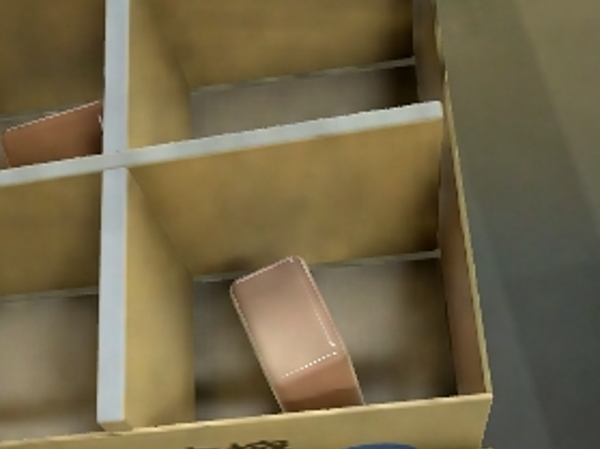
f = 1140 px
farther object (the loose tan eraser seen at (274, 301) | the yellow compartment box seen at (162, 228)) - The yellow compartment box.
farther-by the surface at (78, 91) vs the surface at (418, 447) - 8.2 centimetres.
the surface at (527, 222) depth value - 84.6 centimetres.
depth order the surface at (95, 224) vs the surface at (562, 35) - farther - The surface at (562, 35).
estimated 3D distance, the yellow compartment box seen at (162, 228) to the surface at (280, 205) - 2.7 centimetres.
